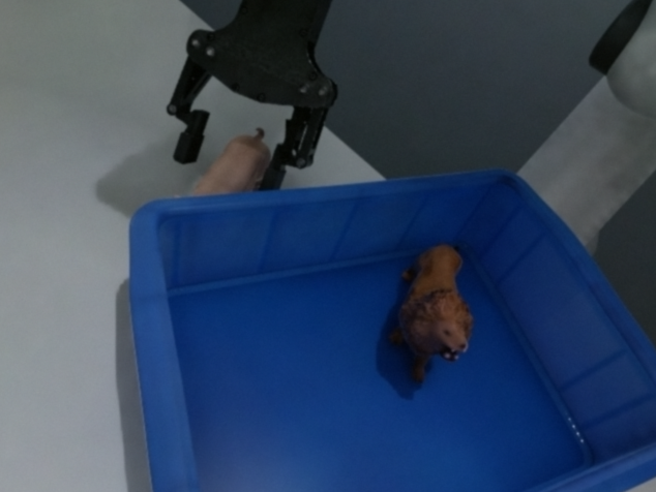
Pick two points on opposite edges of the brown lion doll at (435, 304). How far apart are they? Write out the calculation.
Actual size ≈ 8.0 cm
Edge pixels: (420, 383), (448, 244)
Apparent size = sqrt((448 - 420)^2 + (383 - 244)^2) = 142 px
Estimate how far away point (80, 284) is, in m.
0.292
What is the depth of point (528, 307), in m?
0.337
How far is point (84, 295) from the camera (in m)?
0.289
